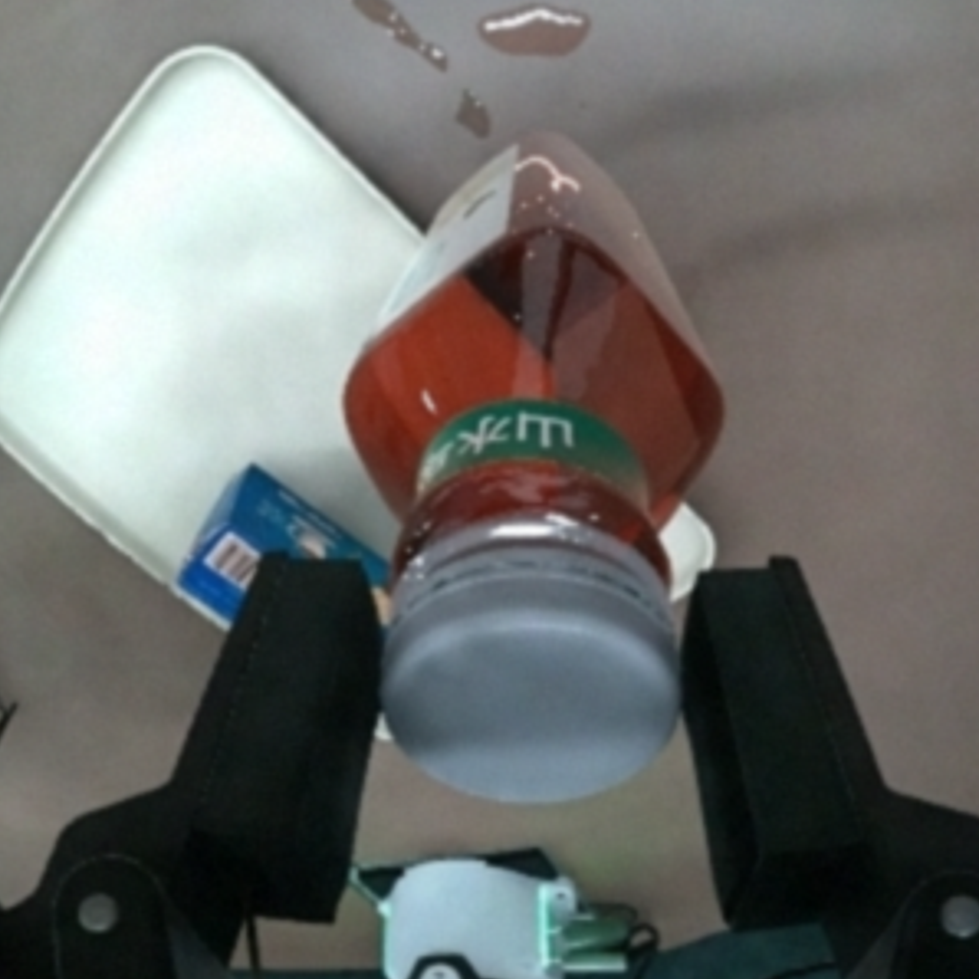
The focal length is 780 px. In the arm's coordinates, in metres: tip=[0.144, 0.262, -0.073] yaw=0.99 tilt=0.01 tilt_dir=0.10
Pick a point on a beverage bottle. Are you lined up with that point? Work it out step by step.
Beverage bottle: at (537, 392)
Going straight down, the gripper lands at: (532, 570)
Offset right in the picture ≈ 0.000 m
Offset up in the picture ≈ 0.019 m
Picture right, in the arm's axes = (cos(yaw), sin(yaw)) = (cos(0.99), sin(0.99)) = (0.549, 0.836)
Picture up, in the arm's axes = (-sin(yaw), cos(yaw)) = (-0.836, 0.549)
Move = offset right × picture right + offset up × picture up = 0.000 × (0.549, 0.836) + 0.019 × (-0.836, 0.549) = (-0.016, 0.010) m
Target = tip + move = (0.144, 0.262) + (-0.016, 0.010) = (0.128, 0.272) m
Length of the move = √((-0.016)² + 0.010²) = 0.019 m
Lined up (within 0.02 m)? 0.019 < 0.02, so yes
